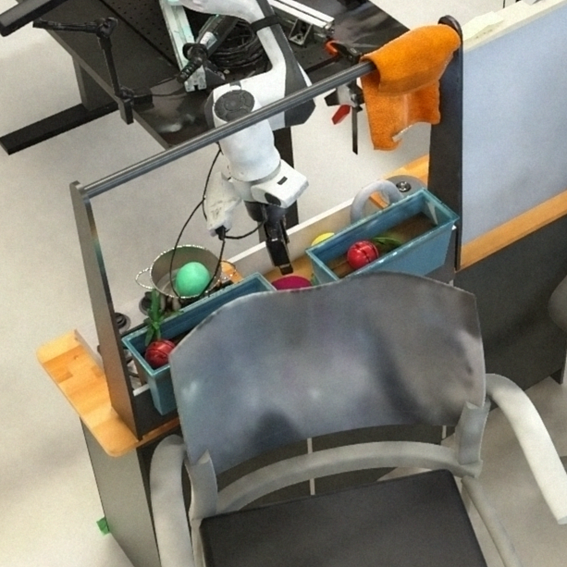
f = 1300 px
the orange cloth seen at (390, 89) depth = 2.0 m.
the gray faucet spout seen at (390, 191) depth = 2.3 m.
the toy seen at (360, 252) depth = 2.2 m.
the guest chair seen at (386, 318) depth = 2.1 m.
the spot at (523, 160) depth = 2.4 m.
